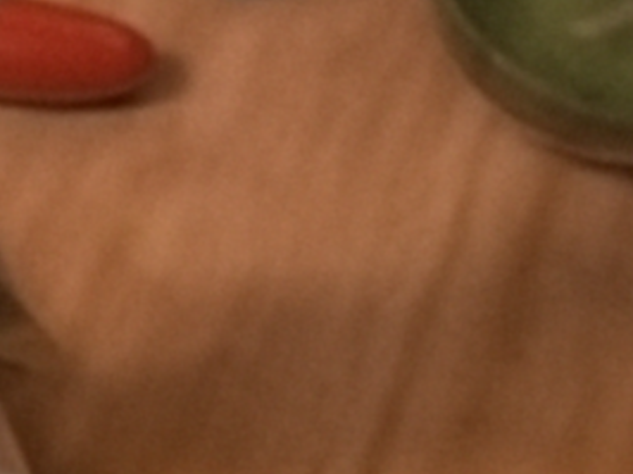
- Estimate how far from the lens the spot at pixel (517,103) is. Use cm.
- Depth: 59.4 cm.
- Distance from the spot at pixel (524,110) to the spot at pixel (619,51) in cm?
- The distance is about 9.0 cm.
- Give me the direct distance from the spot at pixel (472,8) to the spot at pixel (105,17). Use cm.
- ~16.4 cm
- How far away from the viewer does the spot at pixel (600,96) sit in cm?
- 64.0 cm.
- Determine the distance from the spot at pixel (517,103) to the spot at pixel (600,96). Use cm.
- I get 6.3 cm.
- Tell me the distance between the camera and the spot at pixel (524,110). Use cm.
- Close to 59.6 cm.
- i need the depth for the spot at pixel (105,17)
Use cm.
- The depth is 60.9 cm.
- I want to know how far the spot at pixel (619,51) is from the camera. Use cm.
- Around 66.1 cm.
